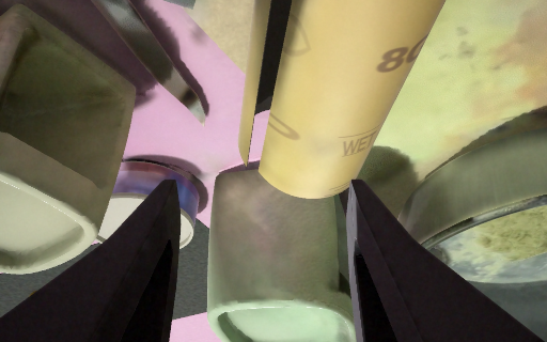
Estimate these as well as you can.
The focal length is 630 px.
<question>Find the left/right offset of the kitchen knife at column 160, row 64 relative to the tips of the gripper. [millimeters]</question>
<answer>55 millimeters to the left</answer>
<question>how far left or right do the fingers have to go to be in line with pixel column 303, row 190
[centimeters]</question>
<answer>1.7 centimeters to the right</answer>
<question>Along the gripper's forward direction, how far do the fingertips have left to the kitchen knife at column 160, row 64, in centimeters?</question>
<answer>16.7 centimeters</answer>
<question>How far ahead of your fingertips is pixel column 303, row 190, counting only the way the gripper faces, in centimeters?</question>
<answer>11.4 centimeters</answer>
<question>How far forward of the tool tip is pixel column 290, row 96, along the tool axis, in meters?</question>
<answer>0.109 meters</answer>
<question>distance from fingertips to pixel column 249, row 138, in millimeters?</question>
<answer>150 millimeters</answer>
